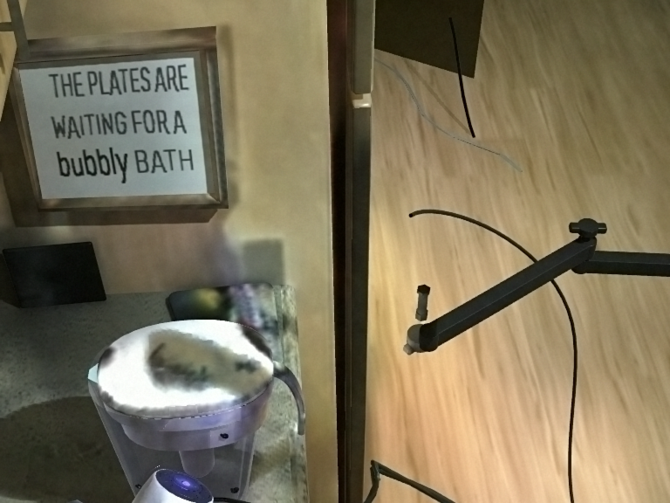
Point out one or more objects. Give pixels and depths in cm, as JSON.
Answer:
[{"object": "black rectangular slab", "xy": [44, 273], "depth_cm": 179.9}, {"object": "pitcher lid", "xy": [160, 370], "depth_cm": 140.0}]

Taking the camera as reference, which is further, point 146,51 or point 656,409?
point 656,409

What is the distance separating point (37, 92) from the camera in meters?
1.57

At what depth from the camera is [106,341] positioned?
1.79 metres

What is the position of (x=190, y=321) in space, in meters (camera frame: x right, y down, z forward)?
(-0.182, 0.089, 1.461)

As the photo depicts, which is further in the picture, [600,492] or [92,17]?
[600,492]

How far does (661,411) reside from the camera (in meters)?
2.79

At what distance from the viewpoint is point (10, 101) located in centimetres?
159.8

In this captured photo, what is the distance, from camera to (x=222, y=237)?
180.1cm

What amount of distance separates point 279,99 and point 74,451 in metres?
0.58

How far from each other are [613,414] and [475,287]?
520mm

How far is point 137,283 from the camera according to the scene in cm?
185.5

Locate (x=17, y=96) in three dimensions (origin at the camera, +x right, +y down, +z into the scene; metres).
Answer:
(-0.428, -0.208, 1.557)

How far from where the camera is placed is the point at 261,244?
1817 mm

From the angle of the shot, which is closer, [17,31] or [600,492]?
[17,31]

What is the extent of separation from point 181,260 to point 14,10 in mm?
698

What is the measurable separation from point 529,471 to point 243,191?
1243mm

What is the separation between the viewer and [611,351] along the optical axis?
2.93 meters
